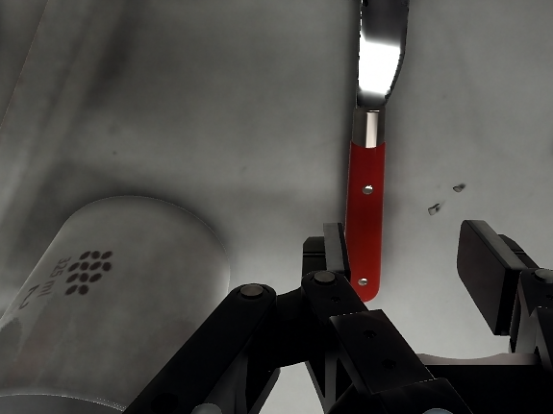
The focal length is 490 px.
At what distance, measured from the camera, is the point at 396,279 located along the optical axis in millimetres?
236

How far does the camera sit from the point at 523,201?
208 millimetres

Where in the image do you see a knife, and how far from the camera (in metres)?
(379, 43), 0.168 metres

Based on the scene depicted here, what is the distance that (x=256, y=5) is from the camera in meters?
0.167

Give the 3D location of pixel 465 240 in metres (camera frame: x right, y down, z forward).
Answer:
(0.063, 0.011, 0.159)

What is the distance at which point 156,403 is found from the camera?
0.291 feet

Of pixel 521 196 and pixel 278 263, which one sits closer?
pixel 521 196

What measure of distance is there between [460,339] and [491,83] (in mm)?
145

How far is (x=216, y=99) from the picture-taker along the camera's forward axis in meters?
0.187

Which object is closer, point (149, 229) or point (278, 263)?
point (149, 229)

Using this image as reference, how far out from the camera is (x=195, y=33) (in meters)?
0.173

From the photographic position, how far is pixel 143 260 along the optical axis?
0.590 ft

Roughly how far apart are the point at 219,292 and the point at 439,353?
13.7 centimetres

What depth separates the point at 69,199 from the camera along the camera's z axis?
0.215 metres

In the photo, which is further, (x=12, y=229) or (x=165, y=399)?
(x=12, y=229)

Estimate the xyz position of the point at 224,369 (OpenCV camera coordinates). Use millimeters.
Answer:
(-10, 32, 96)

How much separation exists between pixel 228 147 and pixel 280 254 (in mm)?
60

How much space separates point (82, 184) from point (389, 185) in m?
0.131
